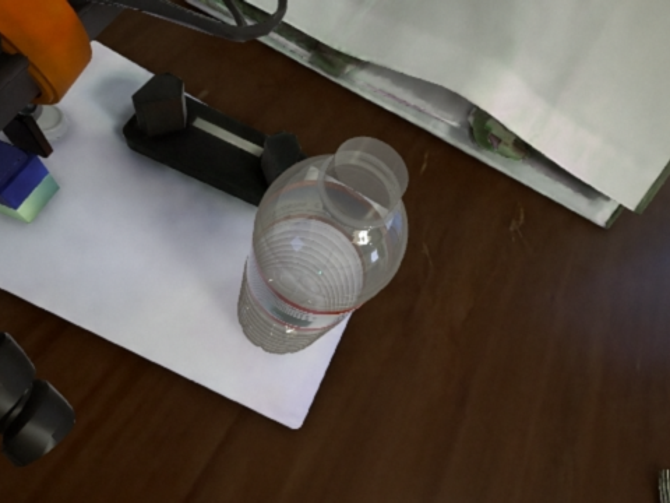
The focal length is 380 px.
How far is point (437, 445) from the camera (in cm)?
29.4
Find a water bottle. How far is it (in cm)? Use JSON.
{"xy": [353, 201], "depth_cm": 11.3}
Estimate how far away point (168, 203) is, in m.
0.29
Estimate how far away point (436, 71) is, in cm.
34.1
